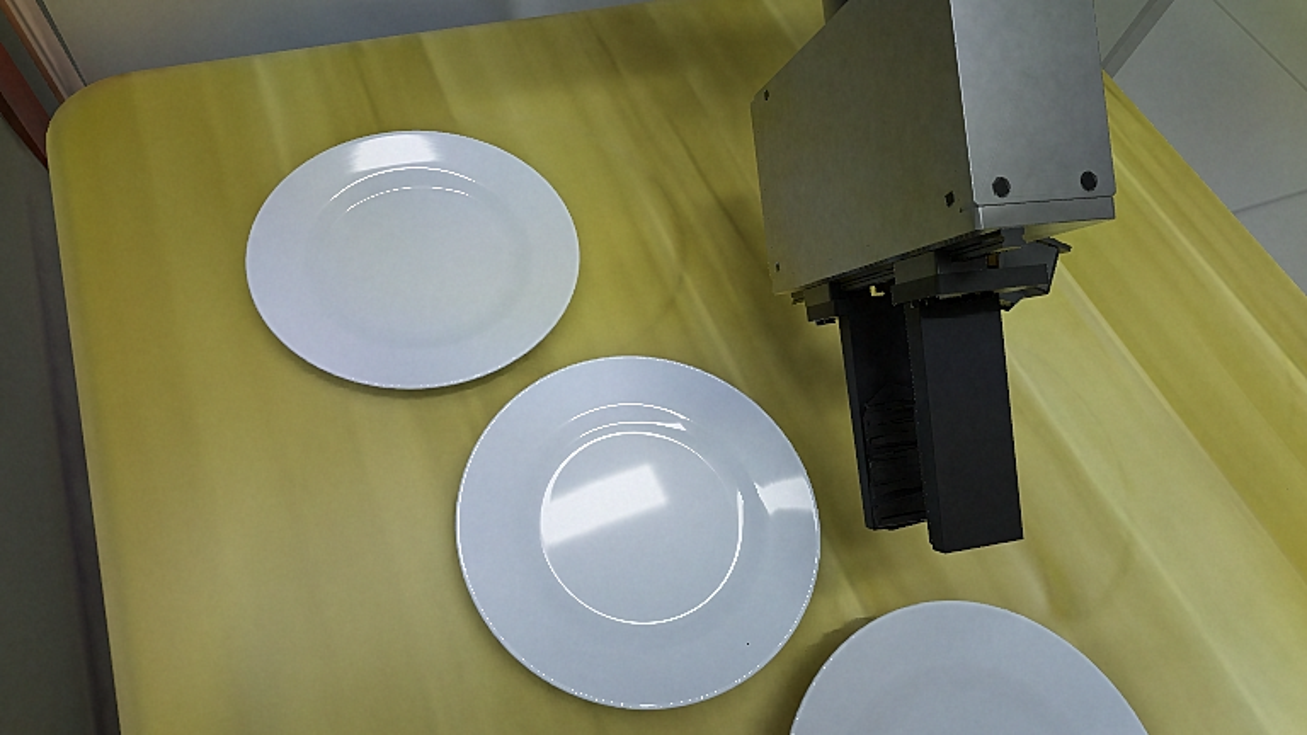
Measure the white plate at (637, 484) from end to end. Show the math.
True size ≈ 14.3 cm
Edges: (456, 532), (819, 532)
Size in the image = 819 - 456 = 363 px
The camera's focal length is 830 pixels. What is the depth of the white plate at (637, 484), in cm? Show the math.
Distance from the camera = focal length · true size / size in the image = 830 · 14.3 / 363 = 32.7 cm
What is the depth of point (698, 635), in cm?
31.2
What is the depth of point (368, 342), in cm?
35.2
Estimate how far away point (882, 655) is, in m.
0.295
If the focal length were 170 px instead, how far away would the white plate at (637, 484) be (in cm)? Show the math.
Distance from the camera = focal length · true size / size in the image = 170 · 14.3 / 363 = 6.7 cm
